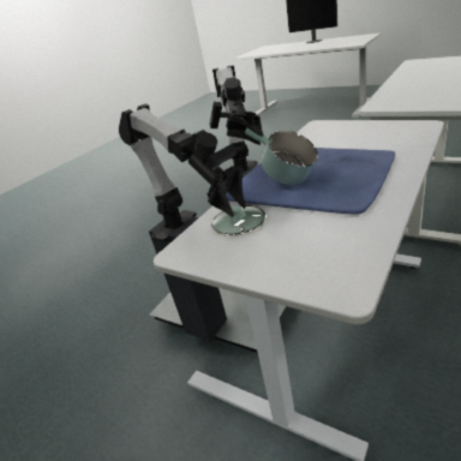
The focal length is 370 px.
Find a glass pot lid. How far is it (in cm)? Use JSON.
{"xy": [219, 223], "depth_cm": 110.8}
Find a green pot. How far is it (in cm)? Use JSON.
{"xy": [293, 154], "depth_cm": 131.2}
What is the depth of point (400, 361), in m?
1.483
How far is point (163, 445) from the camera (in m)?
1.351
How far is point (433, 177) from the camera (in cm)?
270.5
